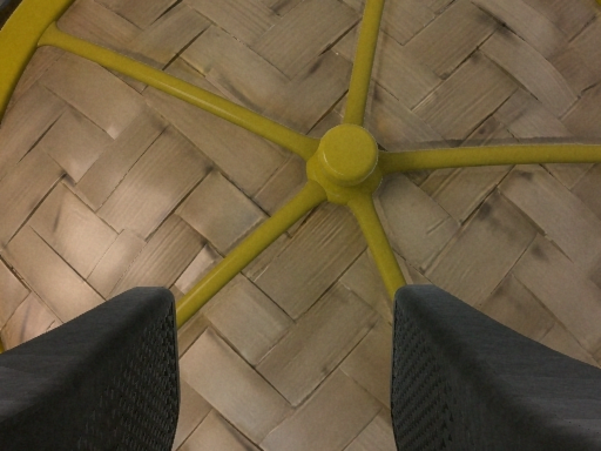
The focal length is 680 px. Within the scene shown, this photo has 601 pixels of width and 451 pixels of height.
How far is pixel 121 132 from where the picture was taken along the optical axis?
17.5 cm

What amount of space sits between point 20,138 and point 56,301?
0.156 feet

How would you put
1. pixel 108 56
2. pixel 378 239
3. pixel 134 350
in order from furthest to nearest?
pixel 108 56 > pixel 378 239 > pixel 134 350

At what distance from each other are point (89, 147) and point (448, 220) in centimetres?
9.4

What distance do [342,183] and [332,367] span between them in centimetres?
4.3

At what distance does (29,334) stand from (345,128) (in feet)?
0.31

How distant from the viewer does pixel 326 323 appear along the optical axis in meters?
0.16

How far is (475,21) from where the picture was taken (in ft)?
0.60

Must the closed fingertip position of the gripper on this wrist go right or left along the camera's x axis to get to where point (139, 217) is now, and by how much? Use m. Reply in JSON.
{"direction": "left", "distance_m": 0.038}

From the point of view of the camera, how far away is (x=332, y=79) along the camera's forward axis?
17.0 centimetres

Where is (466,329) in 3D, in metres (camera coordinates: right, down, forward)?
(0.019, 0.012, 0.077)

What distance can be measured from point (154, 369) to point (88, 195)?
0.310ft

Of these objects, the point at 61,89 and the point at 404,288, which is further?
the point at 61,89

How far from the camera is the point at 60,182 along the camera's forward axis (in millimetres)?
177

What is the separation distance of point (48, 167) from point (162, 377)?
4.06 inches

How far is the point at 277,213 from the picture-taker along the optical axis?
0.16m

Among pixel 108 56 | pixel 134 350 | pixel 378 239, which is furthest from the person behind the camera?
pixel 108 56

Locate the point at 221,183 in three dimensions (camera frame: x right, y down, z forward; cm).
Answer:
(-1.9, -1.0, 16.5)

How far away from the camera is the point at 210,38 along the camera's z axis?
0.18 m

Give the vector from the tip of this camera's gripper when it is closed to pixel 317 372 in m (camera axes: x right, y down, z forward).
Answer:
(0.006, 0.017, 0.052)

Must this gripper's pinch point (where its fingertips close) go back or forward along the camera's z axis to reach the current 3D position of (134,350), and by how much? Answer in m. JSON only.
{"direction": "back", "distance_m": 0.024}

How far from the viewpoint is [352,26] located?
178 millimetres

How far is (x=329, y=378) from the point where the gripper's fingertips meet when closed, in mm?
56

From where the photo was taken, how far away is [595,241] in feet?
0.56

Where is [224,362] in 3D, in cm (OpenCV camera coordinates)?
(-1.8, 3.2, 16.0)

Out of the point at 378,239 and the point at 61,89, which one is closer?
the point at 378,239

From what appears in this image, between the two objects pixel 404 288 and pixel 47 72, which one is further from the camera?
pixel 47 72
